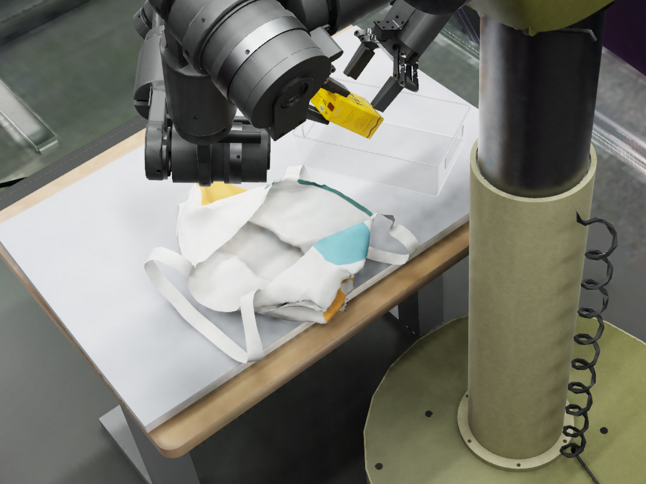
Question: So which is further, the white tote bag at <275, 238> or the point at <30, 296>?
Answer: I think the point at <30, 296>.

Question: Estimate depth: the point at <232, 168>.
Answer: Roughly 1.19 m.

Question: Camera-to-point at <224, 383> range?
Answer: 1.57 m or so.

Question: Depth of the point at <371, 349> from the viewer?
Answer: I'd say 2.37 m.

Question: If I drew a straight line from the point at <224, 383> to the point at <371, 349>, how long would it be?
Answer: Looks like 0.83 m.

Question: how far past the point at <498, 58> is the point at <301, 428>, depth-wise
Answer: Around 1.06 m deeper.

